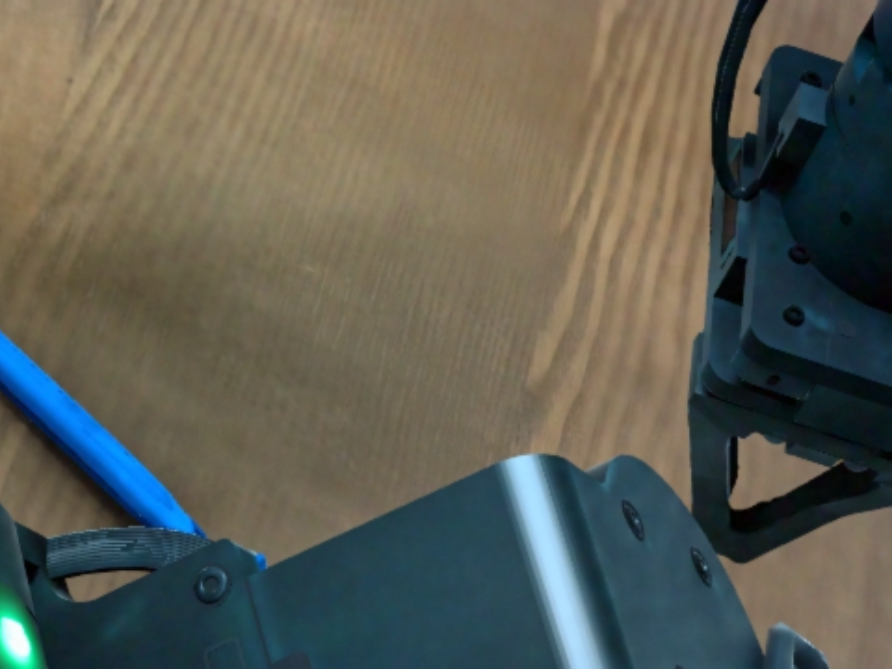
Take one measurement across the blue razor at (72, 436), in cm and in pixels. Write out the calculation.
Physical size ≈ 1.3 cm
Edges: (61, 448), (92, 416)
Size in pixels = sqrt((92 - 61)^2 + (448 - 416)^2) = 45 px
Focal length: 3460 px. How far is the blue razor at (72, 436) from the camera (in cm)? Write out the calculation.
Depth = focal length * physical size / size in pixels = 3460 * 1.3 / 45 = 100.0 cm
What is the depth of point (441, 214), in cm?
115.7
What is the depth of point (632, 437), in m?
1.152
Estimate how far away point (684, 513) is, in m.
0.522
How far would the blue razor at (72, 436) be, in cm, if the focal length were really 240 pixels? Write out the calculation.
Depth = focal length * physical size / size in pixels = 240 * 1.3 / 45 = 6.9 cm
